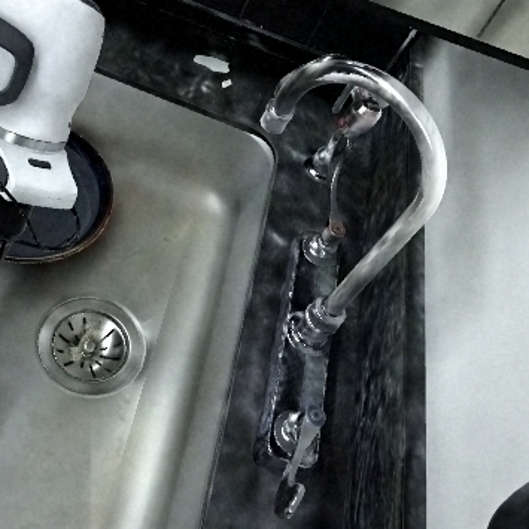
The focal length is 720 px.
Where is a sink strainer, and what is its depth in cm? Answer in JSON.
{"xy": [76, 341], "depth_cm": 81.6}
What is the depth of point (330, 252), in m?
0.73
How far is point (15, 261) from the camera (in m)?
0.79
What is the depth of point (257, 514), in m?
0.58
